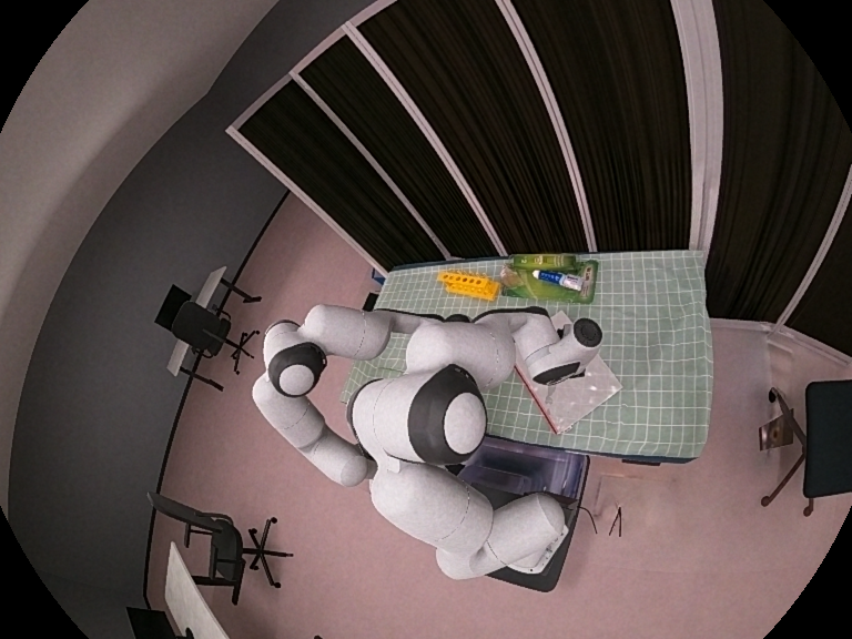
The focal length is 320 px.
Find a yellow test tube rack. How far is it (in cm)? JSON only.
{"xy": [482, 286], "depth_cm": 113.3}
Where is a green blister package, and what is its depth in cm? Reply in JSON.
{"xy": [526, 286], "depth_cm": 109.2}
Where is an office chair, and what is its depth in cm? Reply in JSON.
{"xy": [771, 397], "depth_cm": 84.5}
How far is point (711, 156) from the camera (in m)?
0.552
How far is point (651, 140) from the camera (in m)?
0.652
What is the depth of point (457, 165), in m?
1.252
